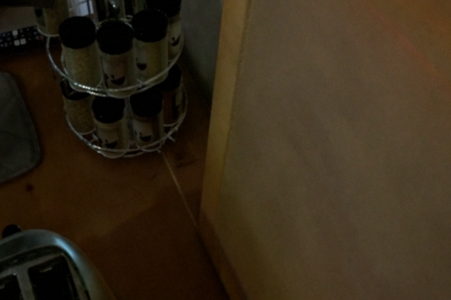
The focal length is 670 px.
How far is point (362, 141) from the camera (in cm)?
42.6
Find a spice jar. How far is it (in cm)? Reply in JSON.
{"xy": [43, 17], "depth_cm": 81.5}
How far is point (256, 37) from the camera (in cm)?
54.3
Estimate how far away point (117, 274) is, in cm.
85.3
